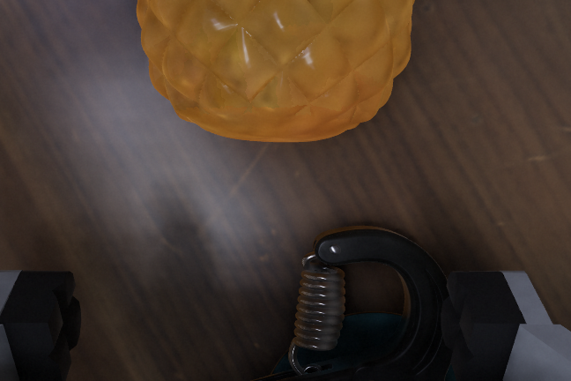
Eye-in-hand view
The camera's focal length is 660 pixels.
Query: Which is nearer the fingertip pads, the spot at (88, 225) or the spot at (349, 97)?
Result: the spot at (349, 97)
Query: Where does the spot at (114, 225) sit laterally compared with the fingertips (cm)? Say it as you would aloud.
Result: left six centimetres
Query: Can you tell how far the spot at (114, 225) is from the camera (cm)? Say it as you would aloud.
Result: twenty-five centimetres
